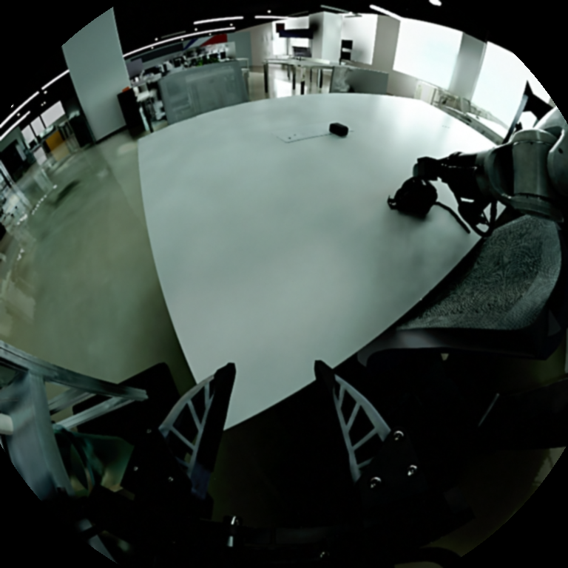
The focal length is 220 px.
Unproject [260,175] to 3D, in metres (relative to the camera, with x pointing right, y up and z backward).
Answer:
(-0.056, 0.263, -0.500)

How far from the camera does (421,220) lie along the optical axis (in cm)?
42.6

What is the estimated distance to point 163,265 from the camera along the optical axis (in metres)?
0.370

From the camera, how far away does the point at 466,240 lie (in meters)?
0.401

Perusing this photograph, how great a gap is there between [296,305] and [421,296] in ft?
0.704

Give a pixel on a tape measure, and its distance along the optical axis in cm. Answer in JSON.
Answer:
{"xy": [414, 200], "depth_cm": 40.2}

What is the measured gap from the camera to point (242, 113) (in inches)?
30.99

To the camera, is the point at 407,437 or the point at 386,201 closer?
the point at 407,437

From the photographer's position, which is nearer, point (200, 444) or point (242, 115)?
point (200, 444)

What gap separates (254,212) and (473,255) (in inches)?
20.74

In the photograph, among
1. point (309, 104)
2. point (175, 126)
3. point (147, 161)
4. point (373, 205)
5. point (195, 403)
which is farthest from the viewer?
point (309, 104)

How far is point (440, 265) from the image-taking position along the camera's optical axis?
365mm

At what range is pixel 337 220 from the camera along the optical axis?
0.417 metres

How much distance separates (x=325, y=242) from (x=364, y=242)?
74 mm

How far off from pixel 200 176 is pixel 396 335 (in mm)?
566

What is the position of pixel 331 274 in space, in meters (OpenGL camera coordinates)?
(0.077, 0.015, -0.355)

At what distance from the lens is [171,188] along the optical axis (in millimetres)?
494

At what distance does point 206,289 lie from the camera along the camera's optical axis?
0.344 meters
